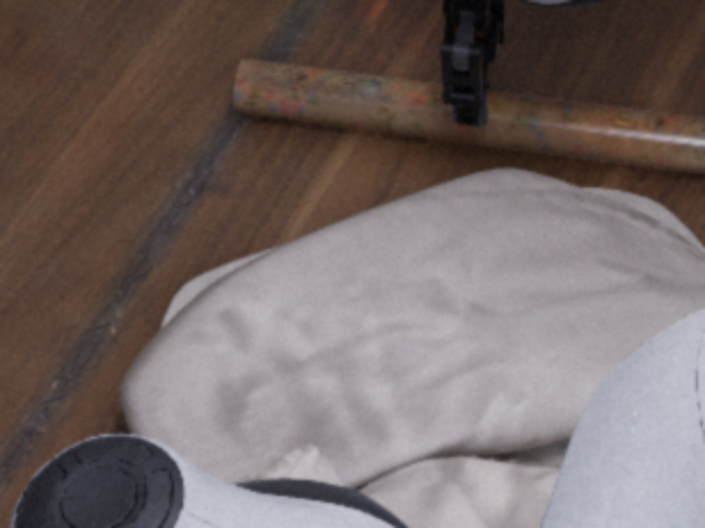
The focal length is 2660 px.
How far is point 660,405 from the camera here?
0.926m

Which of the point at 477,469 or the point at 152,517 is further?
the point at 477,469

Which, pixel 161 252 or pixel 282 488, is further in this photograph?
pixel 161 252

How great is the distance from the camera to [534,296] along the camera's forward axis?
163.1 cm

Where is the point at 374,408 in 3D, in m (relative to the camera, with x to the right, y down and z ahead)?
(0.013, 0.086, 1.580)

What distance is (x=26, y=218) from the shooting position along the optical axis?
1.792m

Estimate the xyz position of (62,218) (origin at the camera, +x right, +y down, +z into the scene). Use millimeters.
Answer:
(-195, -31, 1791)

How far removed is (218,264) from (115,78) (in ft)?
0.598

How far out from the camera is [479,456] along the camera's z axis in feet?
5.372

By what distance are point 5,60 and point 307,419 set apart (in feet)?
1.431

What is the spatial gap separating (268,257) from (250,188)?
0.169 m

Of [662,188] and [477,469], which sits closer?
[477,469]

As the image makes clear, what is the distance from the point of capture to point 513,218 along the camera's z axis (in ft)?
5.555

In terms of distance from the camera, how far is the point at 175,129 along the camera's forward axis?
1.836 meters

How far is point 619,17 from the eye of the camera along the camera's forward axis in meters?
1.888

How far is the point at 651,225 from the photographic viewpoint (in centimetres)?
171.5

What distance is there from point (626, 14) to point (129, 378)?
485 mm
